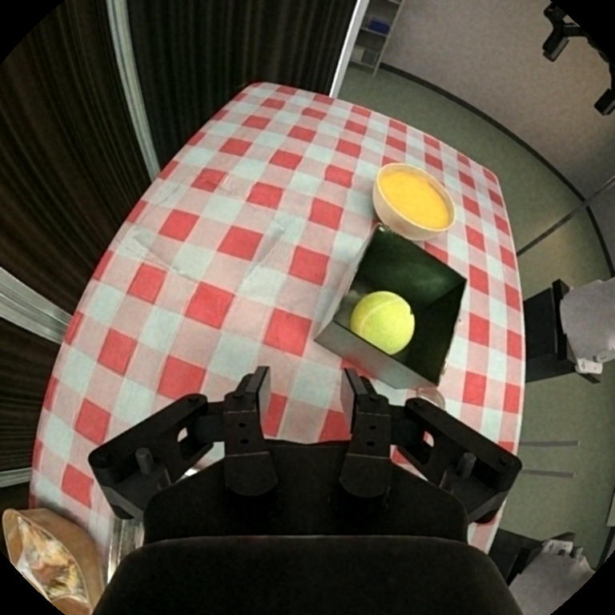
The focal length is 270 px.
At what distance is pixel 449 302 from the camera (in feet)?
0.80

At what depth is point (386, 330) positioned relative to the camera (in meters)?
0.22

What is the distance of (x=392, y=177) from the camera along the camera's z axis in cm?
31.9

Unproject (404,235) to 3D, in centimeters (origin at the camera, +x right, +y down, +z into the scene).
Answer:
(11.8, -8.8, 30.5)

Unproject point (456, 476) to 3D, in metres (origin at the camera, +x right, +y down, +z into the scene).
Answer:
(0.047, 0.054, 0.065)

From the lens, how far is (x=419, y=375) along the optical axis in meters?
0.19

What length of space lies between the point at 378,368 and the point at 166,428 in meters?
0.19

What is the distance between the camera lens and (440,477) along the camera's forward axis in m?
0.08

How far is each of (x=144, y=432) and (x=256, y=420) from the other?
0.04 metres

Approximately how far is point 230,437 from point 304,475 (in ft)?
0.08

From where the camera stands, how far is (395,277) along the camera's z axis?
0.918 feet

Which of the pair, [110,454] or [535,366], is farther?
[535,366]

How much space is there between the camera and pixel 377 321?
0.23m

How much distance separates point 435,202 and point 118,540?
53.8 cm

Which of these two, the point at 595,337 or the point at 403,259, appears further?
the point at 595,337

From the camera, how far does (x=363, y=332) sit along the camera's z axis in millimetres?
233

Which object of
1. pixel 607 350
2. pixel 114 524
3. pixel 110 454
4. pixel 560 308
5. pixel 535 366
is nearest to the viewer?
pixel 110 454
